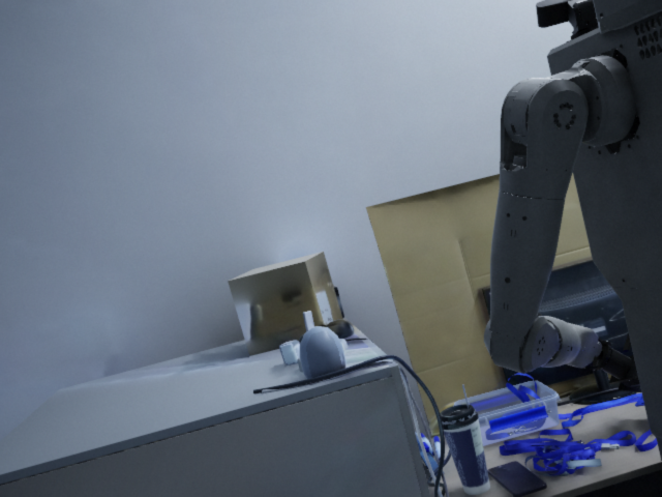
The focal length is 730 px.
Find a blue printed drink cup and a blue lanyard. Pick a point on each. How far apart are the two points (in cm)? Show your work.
Blue printed drink cup: at (472, 454), depth ≈ 158.7 cm
Blue lanyard: at (626, 442), depth ≈ 165.6 cm
Difference in the image plane ≈ 36.4 cm
Depth difference = 165.6 − 158.7 = 6.9 cm
Total distance = √(difference in the image plane² + depth difference²) = √(36.4² + 6.9²) = 37.0 cm
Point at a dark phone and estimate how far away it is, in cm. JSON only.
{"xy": [525, 479], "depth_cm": 159.1}
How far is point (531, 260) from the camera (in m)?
1.258
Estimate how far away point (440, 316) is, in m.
2.032
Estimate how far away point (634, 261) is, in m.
1.322
